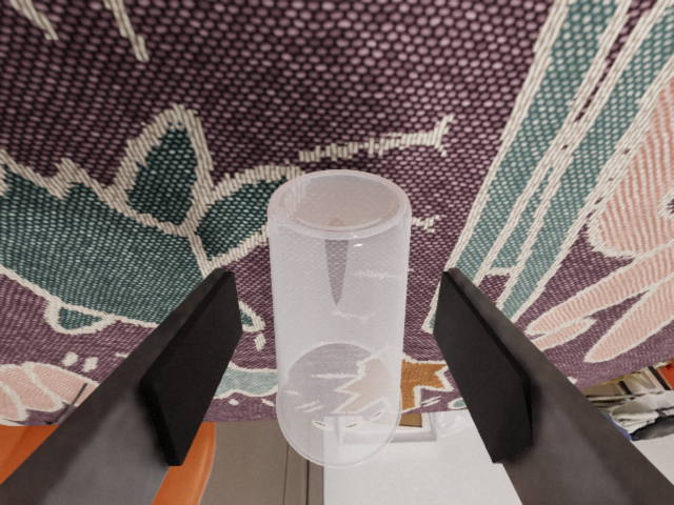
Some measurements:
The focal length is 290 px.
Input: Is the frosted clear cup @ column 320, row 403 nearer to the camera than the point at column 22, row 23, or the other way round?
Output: point at column 22, row 23
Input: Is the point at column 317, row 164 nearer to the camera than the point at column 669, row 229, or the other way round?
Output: point at column 317, row 164
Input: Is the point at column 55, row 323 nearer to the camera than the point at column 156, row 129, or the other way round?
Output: point at column 156, row 129
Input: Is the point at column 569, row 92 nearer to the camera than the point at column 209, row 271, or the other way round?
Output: point at column 569, row 92
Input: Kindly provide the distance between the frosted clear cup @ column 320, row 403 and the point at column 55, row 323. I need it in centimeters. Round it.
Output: 18
